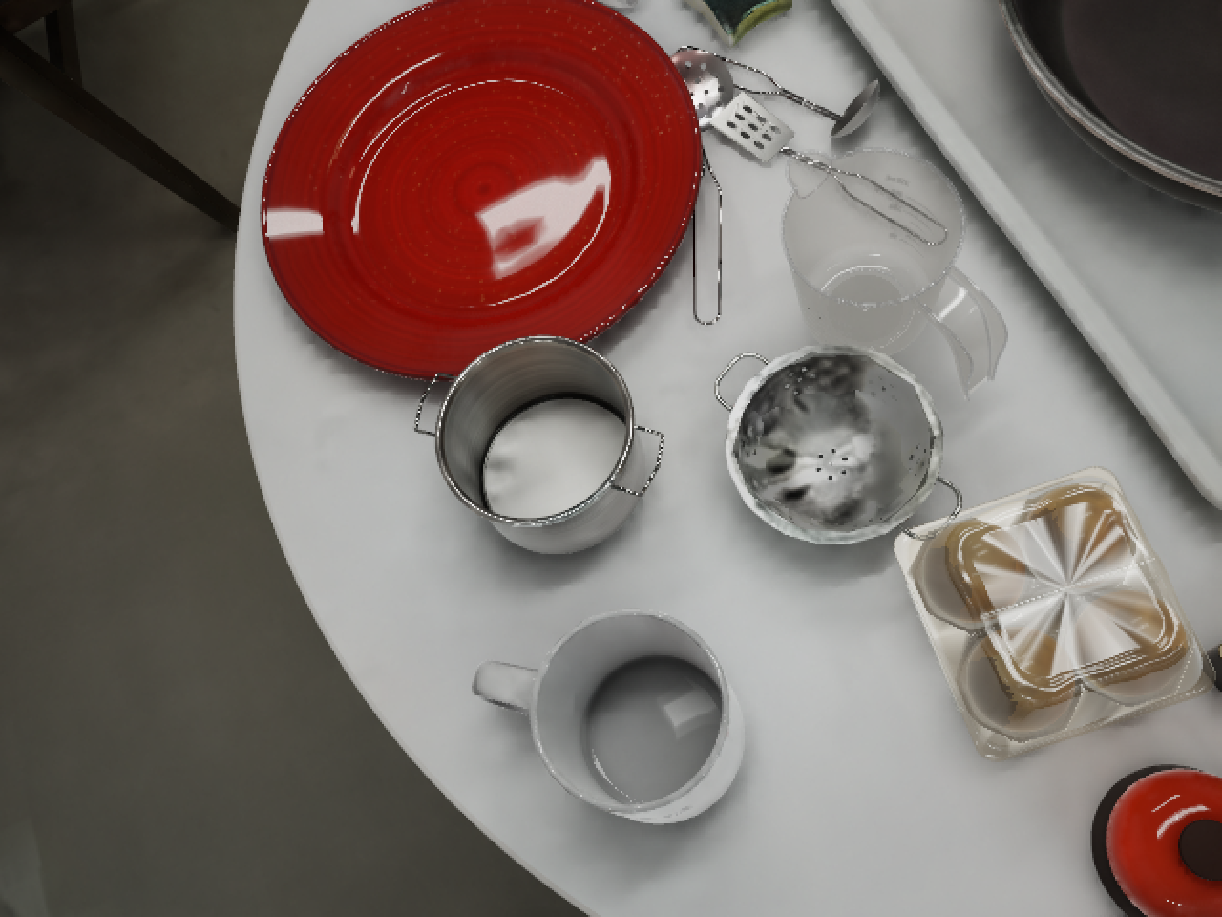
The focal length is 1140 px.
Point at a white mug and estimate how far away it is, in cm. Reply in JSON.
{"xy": [655, 757], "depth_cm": 53.6}
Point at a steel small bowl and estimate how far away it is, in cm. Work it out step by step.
Position in the image: (785, 495)
Endpoints: (727, 458), (942, 432)
Size in the image = sqrt((942 - 727)^2 + (458 - 432)^2) = 217 px
Physical size: about 10.0 cm
Depth = focal length * physical size / size in the image = 1140 * 10.0 / 217 = 52.5 cm
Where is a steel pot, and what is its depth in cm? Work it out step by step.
Position in the image: (533, 426)
Endpoints: (480, 355), (610, 536)
Size in the image = sqrt((610 - 480)^2 + (536 - 355)^2) = 223 px
Physical size: about 11.1 cm
Depth = focal length * physical size / size in the image = 1140 * 11.1 / 223 = 56.7 cm
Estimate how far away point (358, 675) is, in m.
0.582
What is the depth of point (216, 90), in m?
1.693
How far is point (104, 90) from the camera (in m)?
1.732
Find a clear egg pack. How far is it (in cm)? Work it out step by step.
Position in the image: (1060, 564)
Endpoints: (1013, 492), (1095, 731)
Size in the image = sqrt((1095 - 1013)^2 + (731 - 492)^2) = 253 px
Physical size: about 10.6 cm
Depth = focal length * physical size / size in the image = 1140 * 10.6 / 253 = 47.8 cm
